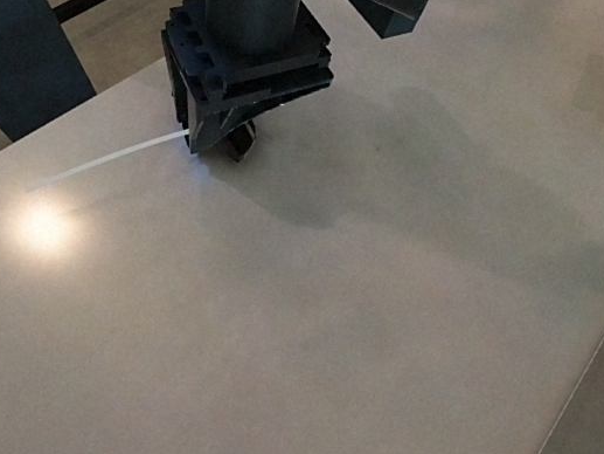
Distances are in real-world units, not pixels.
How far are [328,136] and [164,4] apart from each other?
1.40m

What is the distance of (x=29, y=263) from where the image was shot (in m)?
0.28

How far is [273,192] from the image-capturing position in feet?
1.04

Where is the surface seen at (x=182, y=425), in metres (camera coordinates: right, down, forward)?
(-0.075, 0.114, 0.260)

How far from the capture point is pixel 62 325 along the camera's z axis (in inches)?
10.55

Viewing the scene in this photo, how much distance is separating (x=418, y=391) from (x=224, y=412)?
0.400ft

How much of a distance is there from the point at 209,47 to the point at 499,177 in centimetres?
26.2

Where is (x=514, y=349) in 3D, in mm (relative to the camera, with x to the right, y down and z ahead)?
(137, 74, 300)

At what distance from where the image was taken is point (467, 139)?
357mm

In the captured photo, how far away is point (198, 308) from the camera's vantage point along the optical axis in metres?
0.28

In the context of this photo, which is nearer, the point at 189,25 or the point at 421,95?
the point at 189,25

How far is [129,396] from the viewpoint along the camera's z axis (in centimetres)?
26.1

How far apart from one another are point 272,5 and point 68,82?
473 mm

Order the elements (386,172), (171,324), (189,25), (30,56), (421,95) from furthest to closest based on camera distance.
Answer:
(30,56) > (421,95) > (386,172) > (171,324) > (189,25)

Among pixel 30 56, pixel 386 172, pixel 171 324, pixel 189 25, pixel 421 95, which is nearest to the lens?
pixel 189 25

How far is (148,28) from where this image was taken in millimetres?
1299

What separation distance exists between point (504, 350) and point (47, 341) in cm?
30.2

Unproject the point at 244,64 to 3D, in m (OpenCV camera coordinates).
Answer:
(-0.035, -0.098, 0.217)

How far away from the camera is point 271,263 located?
0.981ft

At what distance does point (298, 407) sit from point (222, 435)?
48mm

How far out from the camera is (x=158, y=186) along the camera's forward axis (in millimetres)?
309

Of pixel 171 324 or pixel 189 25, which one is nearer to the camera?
pixel 189 25

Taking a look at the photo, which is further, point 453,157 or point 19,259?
point 453,157
